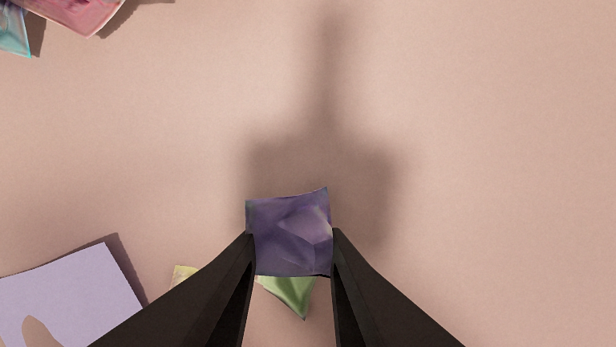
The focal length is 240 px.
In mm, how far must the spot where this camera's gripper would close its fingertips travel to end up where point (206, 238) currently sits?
90

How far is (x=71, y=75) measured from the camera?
0.16 meters

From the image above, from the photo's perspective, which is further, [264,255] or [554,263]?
[554,263]

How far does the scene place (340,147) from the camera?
0.502 ft

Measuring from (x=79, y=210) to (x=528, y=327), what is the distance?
0.32 metres

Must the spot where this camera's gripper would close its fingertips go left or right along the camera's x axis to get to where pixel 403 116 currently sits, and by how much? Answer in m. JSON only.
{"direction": "right", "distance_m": 0.064}

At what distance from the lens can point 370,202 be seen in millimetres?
156

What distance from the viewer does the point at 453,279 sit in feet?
0.52

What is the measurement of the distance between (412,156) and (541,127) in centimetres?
7.3

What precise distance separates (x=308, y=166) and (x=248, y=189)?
4.4 centimetres

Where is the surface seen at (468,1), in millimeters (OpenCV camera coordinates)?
(91, -97, 136)

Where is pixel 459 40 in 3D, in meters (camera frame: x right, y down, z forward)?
(0.087, -0.076, 0.139)

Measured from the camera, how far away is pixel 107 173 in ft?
0.56

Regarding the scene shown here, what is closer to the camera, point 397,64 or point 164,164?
point 397,64

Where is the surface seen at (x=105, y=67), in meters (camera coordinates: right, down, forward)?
(-0.134, -0.070, 0.160)

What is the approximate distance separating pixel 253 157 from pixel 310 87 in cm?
5.7

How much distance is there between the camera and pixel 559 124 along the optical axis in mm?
140

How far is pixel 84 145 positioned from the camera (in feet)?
0.55

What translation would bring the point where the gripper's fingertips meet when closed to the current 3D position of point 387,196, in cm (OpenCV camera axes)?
(5.7, -1.4, 4.5)

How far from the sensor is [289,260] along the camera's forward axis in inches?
4.17

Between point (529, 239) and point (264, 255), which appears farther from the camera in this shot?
point (529, 239)

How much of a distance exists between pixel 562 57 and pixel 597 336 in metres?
0.17

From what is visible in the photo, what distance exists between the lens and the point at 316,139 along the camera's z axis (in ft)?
0.50

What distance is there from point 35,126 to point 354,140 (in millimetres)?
222

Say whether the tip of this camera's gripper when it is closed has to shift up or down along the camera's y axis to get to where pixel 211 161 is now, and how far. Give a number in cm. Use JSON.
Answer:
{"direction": "up", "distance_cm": 3.6}
